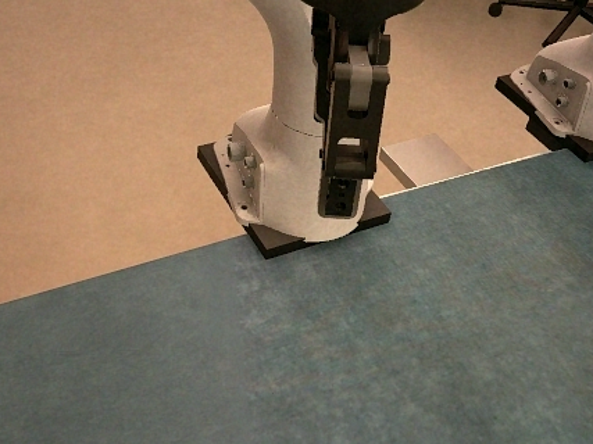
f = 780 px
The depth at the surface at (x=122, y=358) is 776 mm.
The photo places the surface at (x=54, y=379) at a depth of 750 mm.
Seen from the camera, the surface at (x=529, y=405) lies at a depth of 786 mm.
